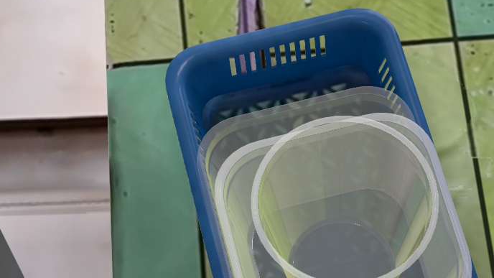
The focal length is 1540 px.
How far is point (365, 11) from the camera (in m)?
1.053
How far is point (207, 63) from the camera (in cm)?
105.2
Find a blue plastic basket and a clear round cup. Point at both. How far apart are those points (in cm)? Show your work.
Blue plastic basket: pixel (347, 62), depth ~ 108.3 cm
Clear round cup: pixel (352, 192), depth ~ 98.5 cm
Gap in the image plane ~ 8.7 cm
Depth gap = 108.3 - 98.5 = 9.8 cm
Total distance = sqrt(gap in the image plane**2 + depth gap**2) = sqrt(8.7**2 + 9.8**2) = 13.1 cm
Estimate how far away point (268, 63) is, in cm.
106.6
